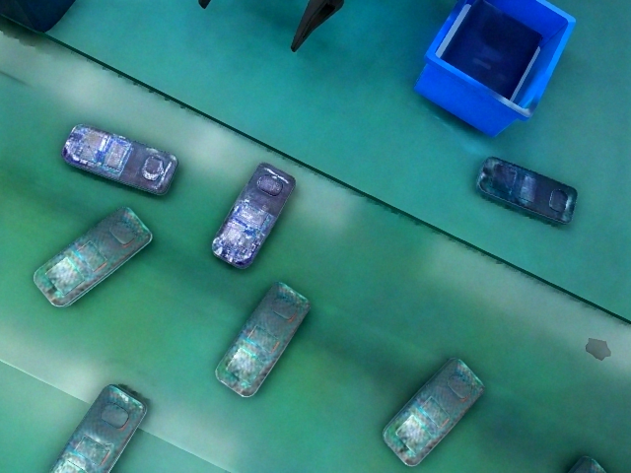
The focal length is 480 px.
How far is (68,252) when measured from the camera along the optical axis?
1.572ft

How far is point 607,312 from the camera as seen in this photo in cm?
54.4

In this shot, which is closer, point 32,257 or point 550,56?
point 32,257

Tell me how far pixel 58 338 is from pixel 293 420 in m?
0.246

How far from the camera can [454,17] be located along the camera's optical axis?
51.6cm

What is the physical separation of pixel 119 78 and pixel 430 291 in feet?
1.375

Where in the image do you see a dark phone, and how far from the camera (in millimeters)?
(550, 191), 546 millimeters

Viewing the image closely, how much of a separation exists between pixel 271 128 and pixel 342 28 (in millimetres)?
157

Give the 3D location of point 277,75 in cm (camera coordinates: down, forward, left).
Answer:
(-18.5, 54.9, 4.3)

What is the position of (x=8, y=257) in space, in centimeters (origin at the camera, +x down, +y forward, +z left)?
(2.1, 48.3, 30.9)

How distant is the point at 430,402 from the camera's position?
489 mm

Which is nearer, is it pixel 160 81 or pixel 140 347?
pixel 140 347

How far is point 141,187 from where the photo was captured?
0.502 meters

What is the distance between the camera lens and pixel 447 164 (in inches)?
21.67

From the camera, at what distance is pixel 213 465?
475 millimetres

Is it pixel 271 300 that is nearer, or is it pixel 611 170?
pixel 271 300

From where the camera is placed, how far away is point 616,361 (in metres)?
0.535

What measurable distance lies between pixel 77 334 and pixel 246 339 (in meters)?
0.168
